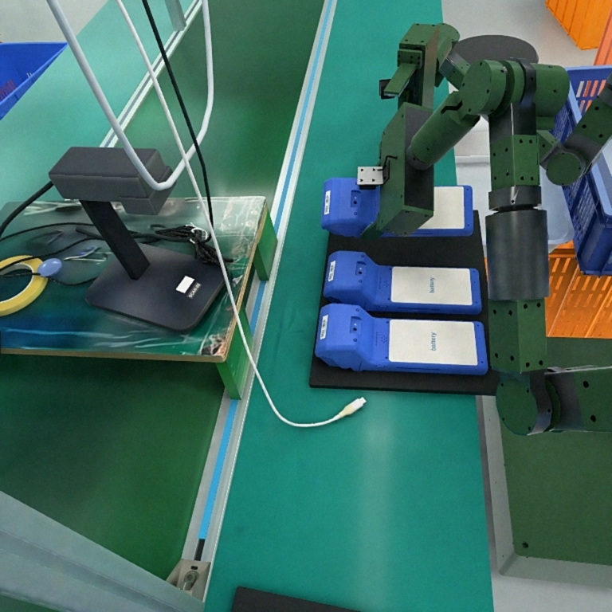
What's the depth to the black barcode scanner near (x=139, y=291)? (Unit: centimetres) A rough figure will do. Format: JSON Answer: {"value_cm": 66}
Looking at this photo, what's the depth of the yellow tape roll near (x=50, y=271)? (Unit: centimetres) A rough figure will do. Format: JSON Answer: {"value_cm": 72}
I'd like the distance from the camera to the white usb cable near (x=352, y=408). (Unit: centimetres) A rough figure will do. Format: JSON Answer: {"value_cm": 65}
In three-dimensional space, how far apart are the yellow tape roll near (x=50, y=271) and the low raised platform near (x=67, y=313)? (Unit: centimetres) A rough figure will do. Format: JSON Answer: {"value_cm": 8}
